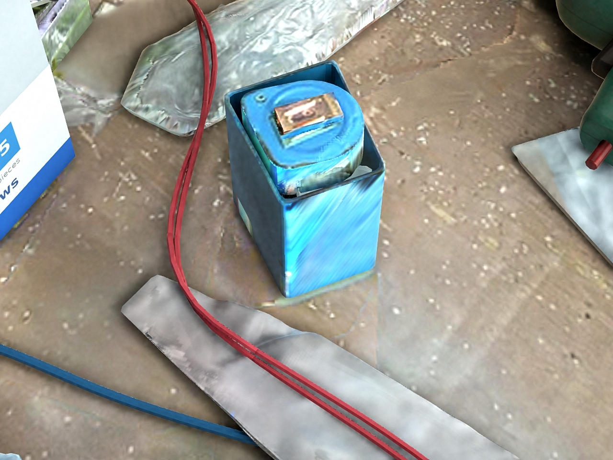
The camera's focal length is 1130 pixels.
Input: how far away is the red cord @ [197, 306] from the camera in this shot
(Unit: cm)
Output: 59.5 centimetres
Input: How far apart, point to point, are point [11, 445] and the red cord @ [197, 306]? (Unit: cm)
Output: 11.7 centimetres
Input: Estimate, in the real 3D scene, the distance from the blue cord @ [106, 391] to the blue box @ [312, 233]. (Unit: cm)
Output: 13.3 centimetres
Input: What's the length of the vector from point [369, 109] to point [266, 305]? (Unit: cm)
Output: 14.8 centimetres
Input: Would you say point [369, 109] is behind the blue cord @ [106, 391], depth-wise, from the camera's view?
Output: Yes
